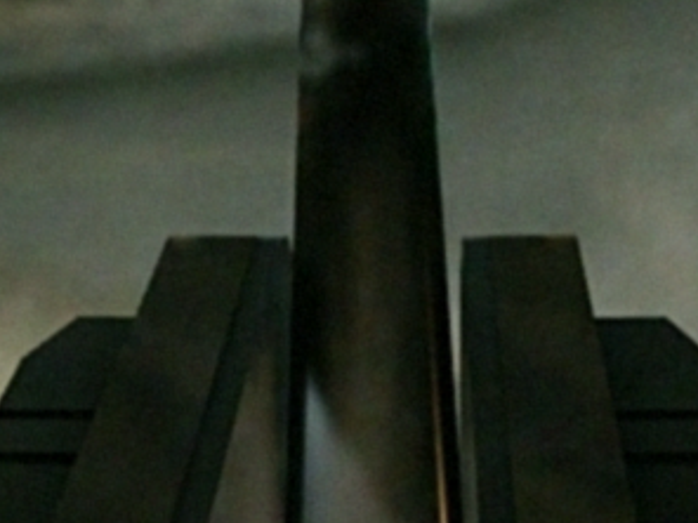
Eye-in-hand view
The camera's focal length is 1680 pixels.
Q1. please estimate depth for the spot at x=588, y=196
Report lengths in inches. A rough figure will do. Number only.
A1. 14

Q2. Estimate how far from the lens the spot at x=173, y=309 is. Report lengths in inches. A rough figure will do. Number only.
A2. 3

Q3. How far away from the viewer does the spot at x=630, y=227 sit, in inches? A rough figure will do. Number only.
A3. 13

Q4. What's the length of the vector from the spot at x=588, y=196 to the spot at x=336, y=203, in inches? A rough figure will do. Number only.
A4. 10

